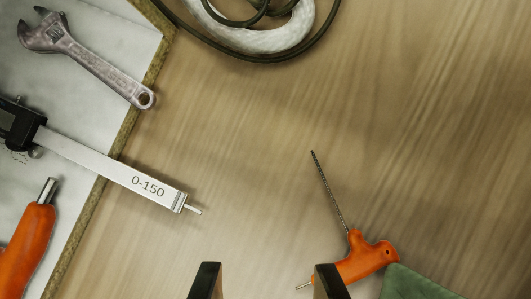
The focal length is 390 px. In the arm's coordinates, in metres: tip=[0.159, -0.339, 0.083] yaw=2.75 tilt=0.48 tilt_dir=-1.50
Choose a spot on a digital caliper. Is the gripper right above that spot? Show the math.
Digital caliper: at (8, 127)
Where the gripper would land: (313, 248)
Offset right in the image ≈ -0.246 m
Offset up in the image ≈ 0.096 m
Image right, in the arm's axes = (cos(yaw), sin(yaw)) = (cos(2.75), sin(2.75)) = (-0.924, 0.382)
Image up, in the arm's axes = (-sin(yaw), cos(yaw)) = (-0.382, -0.924)
Move = offset right × image right + offset up × image up = -0.246 × (-0.924, 0.382) + 0.096 × (-0.382, -0.924) = (0.191, -0.183) m
Goal = tip + move = (0.159, -0.339) + (0.191, -0.183) = (0.350, -0.522) m
Distance to move = √(0.191² + (-0.183)²) = 0.265 m
Lined up (within 0.02 m)? 0.265 ≥ 0.02, so no
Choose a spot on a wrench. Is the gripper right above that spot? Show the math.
Wrench: at (39, 38)
Where the gripper would land: (313, 248)
Offset right in the image ≈ -0.227 m
Offset up in the image ≈ 0.172 m
Image right, in the arm's axes = (cos(yaw), sin(yaw)) = (cos(2.75), sin(2.75)) = (-0.924, 0.382)
Image up, in the arm's axes = (-sin(yaw), cos(yaw)) = (-0.382, -0.924)
Move = offset right × image right + offset up × image up = -0.227 × (-0.924, 0.382) + 0.172 × (-0.382, -0.924) = (0.144, -0.246) m
Goal = tip + move = (0.159, -0.339) + (0.144, -0.246) = (0.303, -0.585) m
Distance to move = √(0.144² + (-0.246)²) = 0.285 m
Lined up (within 0.02 m)? 0.285 ≥ 0.02, so no
